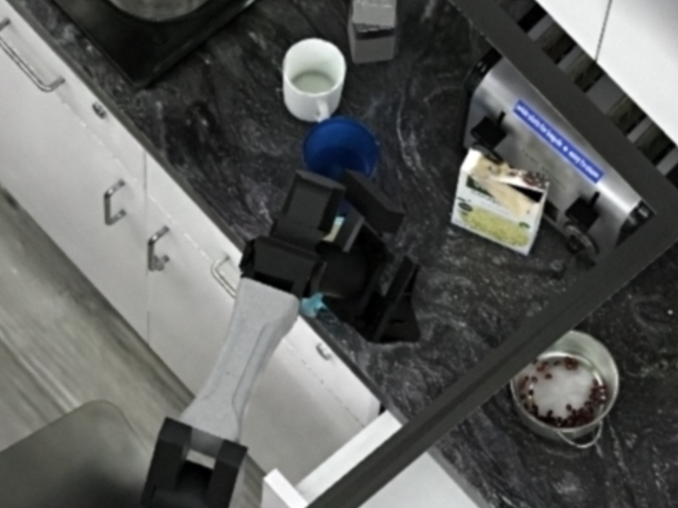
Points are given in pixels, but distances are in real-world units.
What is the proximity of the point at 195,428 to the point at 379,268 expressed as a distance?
32.5 centimetres

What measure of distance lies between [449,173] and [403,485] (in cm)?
36.8

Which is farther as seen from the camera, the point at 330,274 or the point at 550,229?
the point at 550,229

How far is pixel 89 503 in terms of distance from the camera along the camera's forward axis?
455.8cm

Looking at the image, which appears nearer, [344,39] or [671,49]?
[671,49]

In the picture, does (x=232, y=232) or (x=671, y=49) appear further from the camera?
(x=232, y=232)

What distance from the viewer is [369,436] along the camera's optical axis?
4551 millimetres

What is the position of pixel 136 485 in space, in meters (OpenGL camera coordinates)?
(-0.232, -0.264, -4.568)

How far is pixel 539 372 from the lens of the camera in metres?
4.501

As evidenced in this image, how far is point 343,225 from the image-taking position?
4.256 m

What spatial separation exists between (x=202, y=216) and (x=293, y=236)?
0.481 m

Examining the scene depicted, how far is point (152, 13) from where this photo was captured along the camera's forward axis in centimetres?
460.1

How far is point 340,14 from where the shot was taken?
15.253ft

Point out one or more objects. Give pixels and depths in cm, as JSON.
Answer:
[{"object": "silver pot", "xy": [591, 360], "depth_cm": 450.1}, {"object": "cardboard box", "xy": [508, 199], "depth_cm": 440.1}]

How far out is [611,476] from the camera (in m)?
4.462

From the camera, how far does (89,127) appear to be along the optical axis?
4804 mm

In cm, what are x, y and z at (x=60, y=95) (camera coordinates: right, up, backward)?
(-33.5, 19.0, -481.5)

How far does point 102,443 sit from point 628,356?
0.610 meters
